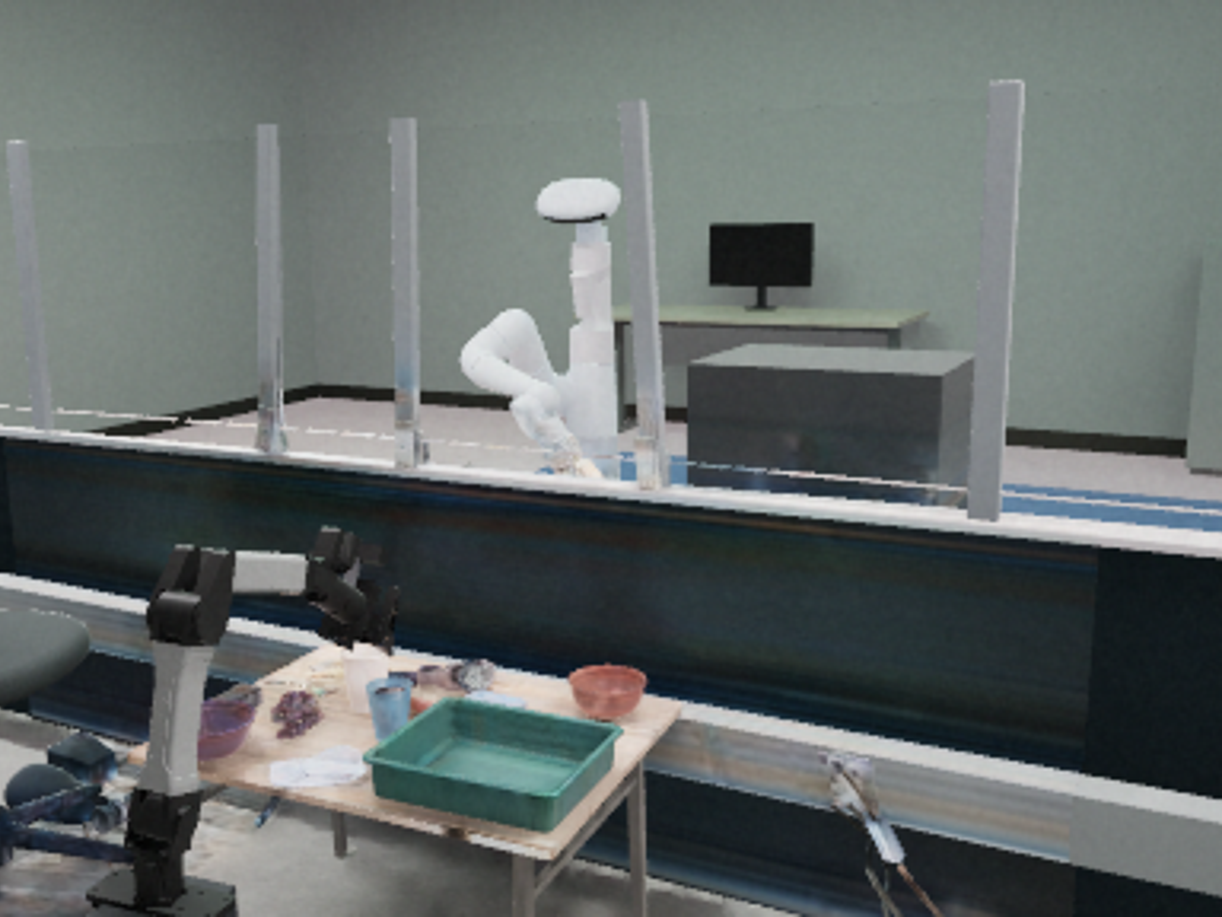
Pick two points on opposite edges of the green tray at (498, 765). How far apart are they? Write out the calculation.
True span ≈ 35.2 cm
Opposite edges: (379, 743), (600, 782)
Span in pixels = √((600 - 379)² + (782 - 743)²) = 224 px
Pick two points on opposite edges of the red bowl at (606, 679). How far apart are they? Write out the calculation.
True span ≈ 12.1 cm
Opposite edges: (572, 692), (642, 692)
Span in pixels = 642 - 572 = 70 px
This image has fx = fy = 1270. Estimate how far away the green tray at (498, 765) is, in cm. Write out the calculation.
Depth = focal length × true span / span in pixels = 1270 × 35.2 / 224 = 199.6 cm
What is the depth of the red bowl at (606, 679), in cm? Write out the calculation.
Depth = focal length × true span / span in pixels = 1270 × 12.1 / 70 = 219.5 cm
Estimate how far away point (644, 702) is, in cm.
232.3
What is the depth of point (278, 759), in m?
2.112
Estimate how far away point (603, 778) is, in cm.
200.2
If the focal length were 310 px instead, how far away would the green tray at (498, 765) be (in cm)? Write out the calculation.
Depth = focal length × true span / span in pixels = 310 × 35.2 / 224 = 48.7 cm
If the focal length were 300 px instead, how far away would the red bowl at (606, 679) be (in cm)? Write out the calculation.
Depth = focal length × true span / span in pixels = 300 × 12.1 / 70 = 51.9 cm
